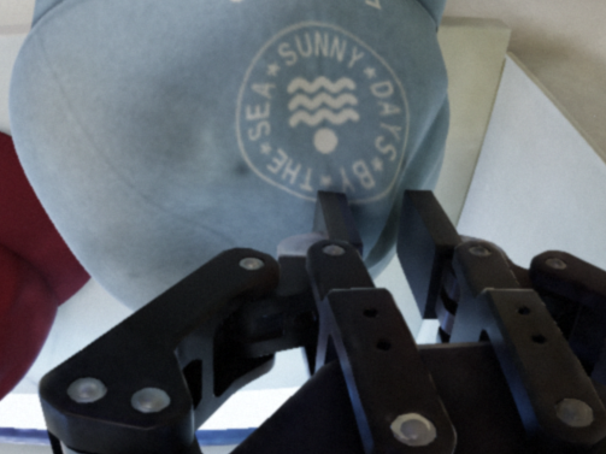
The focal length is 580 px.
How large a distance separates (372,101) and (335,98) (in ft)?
0.04

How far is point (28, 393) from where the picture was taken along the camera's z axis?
1.783ft

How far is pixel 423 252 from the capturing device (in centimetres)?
14.8

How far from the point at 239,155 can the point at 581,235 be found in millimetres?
224

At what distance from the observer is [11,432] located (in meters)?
0.52

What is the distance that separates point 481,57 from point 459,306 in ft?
0.92

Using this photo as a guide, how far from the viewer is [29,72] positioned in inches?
6.88

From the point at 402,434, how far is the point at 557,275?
6.6cm

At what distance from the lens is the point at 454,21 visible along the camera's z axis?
1.134 ft

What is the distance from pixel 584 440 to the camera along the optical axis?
7.2 cm

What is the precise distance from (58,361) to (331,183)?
0.44 metres

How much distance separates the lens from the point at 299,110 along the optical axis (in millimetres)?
156

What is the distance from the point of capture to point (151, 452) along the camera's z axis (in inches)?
3.09

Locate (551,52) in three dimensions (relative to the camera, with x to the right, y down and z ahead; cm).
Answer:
(17.7, -11.8, 37.4)

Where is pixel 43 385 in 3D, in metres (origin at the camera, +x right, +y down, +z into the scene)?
(-0.038, 0.025, 0.080)

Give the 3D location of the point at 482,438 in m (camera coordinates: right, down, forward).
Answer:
(0.027, 0.032, 0.080)

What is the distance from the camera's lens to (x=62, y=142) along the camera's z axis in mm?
168
